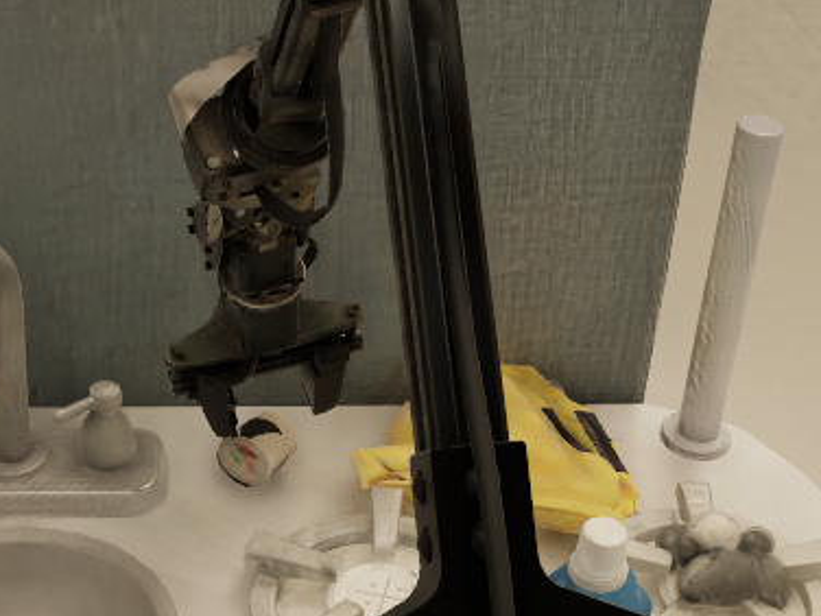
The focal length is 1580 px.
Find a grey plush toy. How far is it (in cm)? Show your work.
Position in the image: (728, 566)
Edge pixels: (670, 557), (783, 564)
Size in the image = √((783 - 670)² + (564 - 557)²) = 113 px
True size ≈ 5.8 cm
Depth = focal length × true size / size in the image = 1580 × 5.8 / 113 = 81.1 cm
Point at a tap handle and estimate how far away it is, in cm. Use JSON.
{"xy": [97, 440], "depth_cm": 81.7}
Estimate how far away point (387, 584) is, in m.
0.782
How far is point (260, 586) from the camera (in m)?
0.775
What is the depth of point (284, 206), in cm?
63.7
